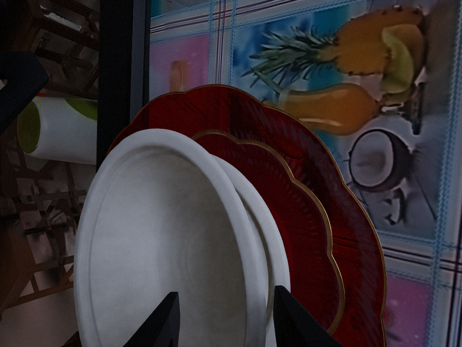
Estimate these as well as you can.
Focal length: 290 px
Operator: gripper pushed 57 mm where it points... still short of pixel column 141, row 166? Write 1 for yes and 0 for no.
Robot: 1
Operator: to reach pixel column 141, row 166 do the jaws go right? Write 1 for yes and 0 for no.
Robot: 0
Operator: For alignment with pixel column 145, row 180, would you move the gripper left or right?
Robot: left
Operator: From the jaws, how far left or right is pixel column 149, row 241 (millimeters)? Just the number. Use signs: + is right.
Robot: -56
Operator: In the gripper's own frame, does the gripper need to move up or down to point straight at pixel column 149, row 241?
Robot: down
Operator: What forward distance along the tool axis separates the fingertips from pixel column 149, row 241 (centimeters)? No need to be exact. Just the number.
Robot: 10
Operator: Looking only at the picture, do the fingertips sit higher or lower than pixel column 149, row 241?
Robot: lower
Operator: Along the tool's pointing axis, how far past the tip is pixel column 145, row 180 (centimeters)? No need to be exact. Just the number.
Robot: 9
